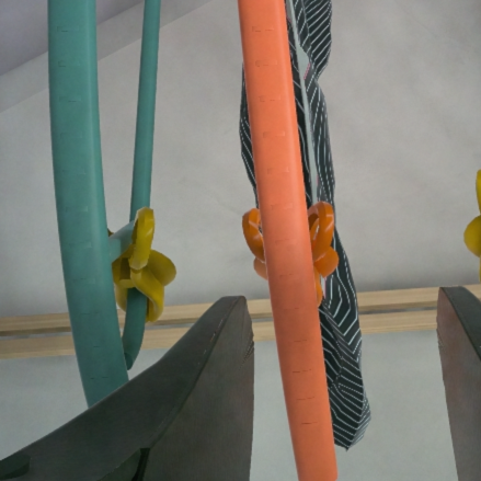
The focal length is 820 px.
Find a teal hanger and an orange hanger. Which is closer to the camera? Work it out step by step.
Teal hanger: pixel (70, 111), depth ≈ 17.4 cm
Orange hanger: pixel (316, 464), depth ≈ 20.2 cm
Compare the depths: 17.4 < 20.2
Closer to the camera: teal hanger
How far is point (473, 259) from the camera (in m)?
0.678
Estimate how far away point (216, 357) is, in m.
0.120
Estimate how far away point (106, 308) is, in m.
0.178
